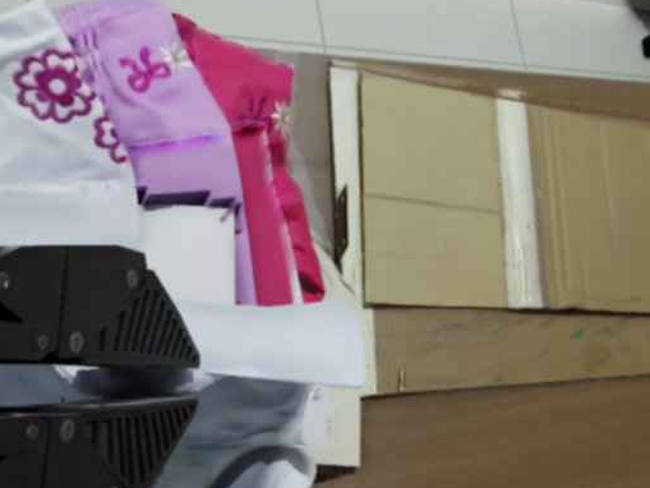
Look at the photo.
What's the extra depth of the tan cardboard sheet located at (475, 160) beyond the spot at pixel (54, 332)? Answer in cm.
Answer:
38.2 cm
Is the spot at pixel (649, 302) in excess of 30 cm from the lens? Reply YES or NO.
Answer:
YES
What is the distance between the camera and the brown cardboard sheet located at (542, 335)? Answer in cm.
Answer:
50.6 cm
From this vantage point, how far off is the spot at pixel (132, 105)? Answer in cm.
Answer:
36.1 cm
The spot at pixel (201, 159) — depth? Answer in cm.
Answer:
37.9 cm
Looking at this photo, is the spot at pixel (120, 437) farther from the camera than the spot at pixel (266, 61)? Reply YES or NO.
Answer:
NO
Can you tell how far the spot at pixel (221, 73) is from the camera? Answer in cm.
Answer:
40.2 cm
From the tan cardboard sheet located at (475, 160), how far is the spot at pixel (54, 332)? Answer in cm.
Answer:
43.3 cm
